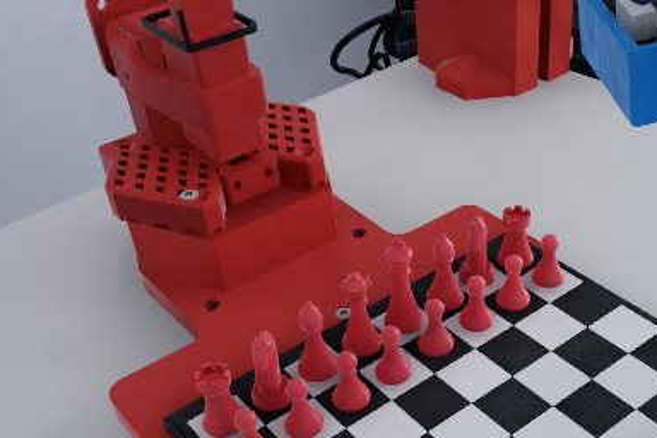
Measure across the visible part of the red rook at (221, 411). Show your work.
True size ~ 2.7 cm
Edges: (213, 366), (226, 437)
Size in the image = sqrt((226 - 213)**2 + (437 - 366)**2) = 72 px
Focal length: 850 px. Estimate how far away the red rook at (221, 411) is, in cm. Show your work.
Depth = focal length * true size / size in the image = 850 * 2.7 / 72 = 31.9 cm
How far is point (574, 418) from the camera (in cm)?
31.5
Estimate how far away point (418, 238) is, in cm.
42.0
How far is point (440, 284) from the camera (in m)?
0.36
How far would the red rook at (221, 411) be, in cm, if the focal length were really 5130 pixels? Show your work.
Depth = focal length * true size / size in the image = 5130 * 2.7 / 72 = 192.4 cm
